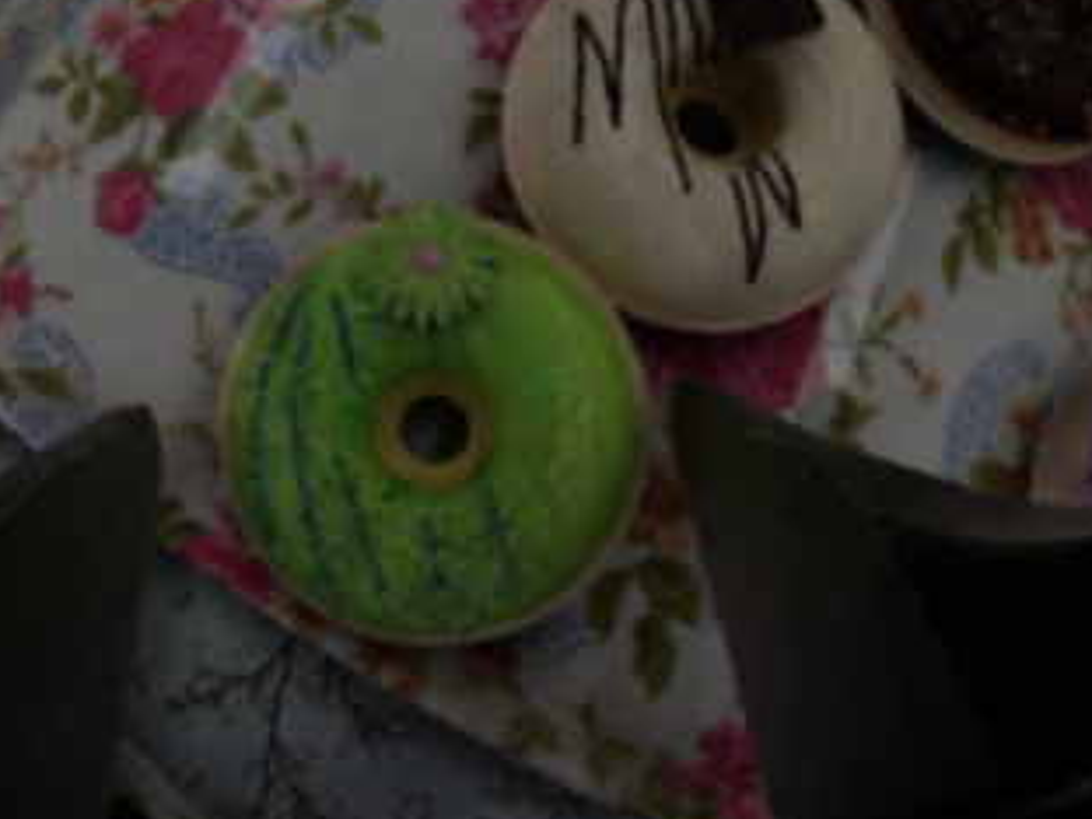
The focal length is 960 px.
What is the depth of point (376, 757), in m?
0.166
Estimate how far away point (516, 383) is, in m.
0.142
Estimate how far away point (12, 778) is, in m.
0.087
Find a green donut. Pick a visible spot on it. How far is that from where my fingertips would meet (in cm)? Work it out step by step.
Where the fingertips would meet: at (407, 387), depth ≈ 14.2 cm
Green donut: at (334, 530), depth ≈ 13.9 cm
Ahead = object depth - fingertip depth = 13.9 - 14.2 = -0.3 cm
Right of the fingertips ≈ -1.1 cm
Down from the fingertips ≈ 2.1 cm
Straight-line distance = sqrt(ahead^2 + right^2 + down^2) = sqrt((-0.3)^2 + (-1.1)^2 + 2.1^2) = 2.4 cm
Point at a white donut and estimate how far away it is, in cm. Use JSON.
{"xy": [841, 152], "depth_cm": 14.5}
